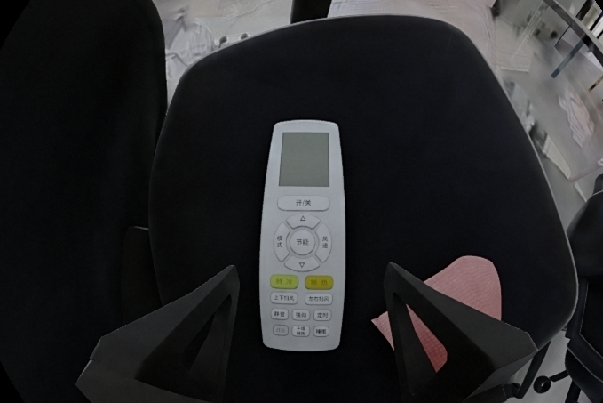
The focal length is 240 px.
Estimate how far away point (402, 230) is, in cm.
17.1
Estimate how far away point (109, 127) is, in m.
0.139
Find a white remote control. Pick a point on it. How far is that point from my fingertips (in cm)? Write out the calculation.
Where the fingertips would meet: at (311, 276), depth ≈ 11.4 cm
White remote control: at (314, 274), depth ≈ 13.4 cm
Forward = object depth − fingertip depth = 13.4 − 11.4 = 2.0 cm
Right of the fingertips ≈ 0.2 cm
Down from the fingertips ≈ 0.5 cm
Total distance = √(forward² + right² + down²) = √(2.0² + 0.2² + 0.5²) = 2.1 cm
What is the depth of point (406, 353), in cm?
8.3
